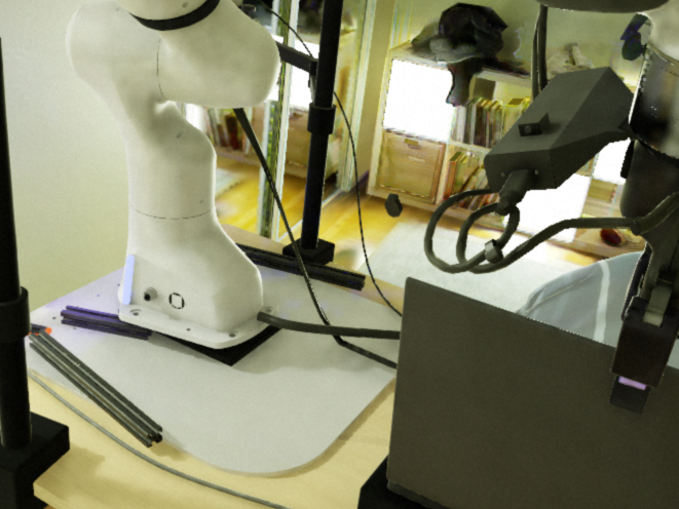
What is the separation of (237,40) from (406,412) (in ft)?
1.53

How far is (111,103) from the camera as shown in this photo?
0.91 m

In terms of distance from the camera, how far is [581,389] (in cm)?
52.3

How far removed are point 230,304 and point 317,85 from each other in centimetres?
36.8

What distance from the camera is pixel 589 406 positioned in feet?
1.73

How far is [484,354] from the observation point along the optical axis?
1.808ft

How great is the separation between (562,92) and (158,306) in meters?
0.68

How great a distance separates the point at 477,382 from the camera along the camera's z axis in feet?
1.86

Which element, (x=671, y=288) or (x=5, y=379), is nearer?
(x=671, y=288)

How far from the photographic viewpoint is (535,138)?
0.39 meters

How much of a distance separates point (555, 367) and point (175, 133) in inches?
23.16

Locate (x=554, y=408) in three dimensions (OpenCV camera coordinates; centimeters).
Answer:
(15.4, 11.1, 54.5)

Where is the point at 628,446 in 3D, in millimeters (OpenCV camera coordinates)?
(201, 134, 529)

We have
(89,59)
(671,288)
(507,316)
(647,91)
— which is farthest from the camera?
(89,59)

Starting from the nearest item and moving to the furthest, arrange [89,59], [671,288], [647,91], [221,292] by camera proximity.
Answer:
[647,91], [671,288], [89,59], [221,292]

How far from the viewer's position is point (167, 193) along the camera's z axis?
94.4cm

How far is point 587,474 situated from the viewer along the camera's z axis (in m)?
0.56

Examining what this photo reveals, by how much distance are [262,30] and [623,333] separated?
0.61 meters

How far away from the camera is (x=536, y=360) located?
0.53 meters

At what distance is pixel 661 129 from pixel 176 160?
25.97 inches

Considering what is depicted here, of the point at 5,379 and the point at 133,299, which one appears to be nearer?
the point at 5,379

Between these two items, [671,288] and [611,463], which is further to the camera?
[611,463]

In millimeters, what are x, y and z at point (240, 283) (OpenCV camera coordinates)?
(-128, 38, 990)
